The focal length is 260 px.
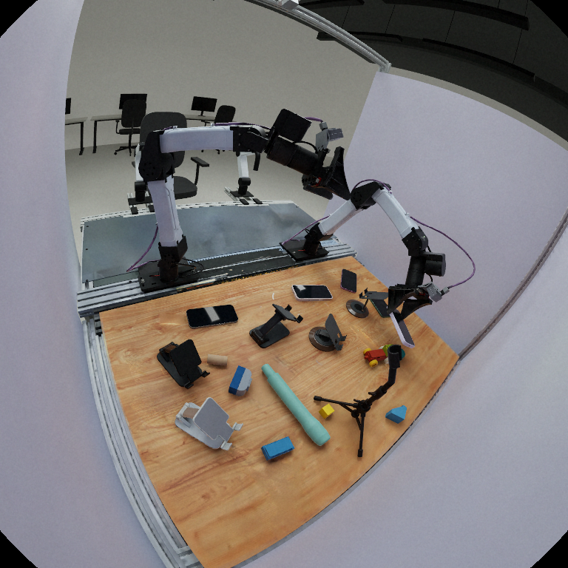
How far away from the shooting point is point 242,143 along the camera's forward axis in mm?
488

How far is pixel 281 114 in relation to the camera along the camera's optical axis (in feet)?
1.523

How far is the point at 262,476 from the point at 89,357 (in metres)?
0.529

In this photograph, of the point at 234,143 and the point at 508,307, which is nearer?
the point at 234,143

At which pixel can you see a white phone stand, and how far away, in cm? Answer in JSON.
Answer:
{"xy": [199, 419], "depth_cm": 40.9}

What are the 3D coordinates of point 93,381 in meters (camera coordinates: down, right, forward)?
(0.245, -0.480, 0.498)

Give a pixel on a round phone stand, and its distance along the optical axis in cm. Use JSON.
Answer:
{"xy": [322, 334], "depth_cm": 76.5}

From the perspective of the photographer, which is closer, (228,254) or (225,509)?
(225,509)

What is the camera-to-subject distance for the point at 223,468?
425 millimetres

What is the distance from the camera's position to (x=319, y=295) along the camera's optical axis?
92.3cm

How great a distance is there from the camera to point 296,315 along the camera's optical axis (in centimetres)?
83.3

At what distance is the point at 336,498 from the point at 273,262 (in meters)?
0.831

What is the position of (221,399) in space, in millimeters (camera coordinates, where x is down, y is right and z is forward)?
(267, -145, 549)

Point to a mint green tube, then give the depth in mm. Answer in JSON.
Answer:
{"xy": [291, 399], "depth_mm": 562}

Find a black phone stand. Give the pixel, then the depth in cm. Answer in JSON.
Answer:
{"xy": [188, 370], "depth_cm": 52.8}

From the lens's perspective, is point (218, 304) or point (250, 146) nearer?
point (250, 146)

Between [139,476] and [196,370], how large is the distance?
0.920ft

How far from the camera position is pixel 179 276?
796 mm

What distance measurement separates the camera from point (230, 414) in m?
0.526

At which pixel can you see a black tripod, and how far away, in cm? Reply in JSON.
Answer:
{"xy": [393, 365], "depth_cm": 44.0}

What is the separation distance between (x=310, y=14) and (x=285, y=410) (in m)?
1.278

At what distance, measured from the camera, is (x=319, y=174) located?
1.773 feet
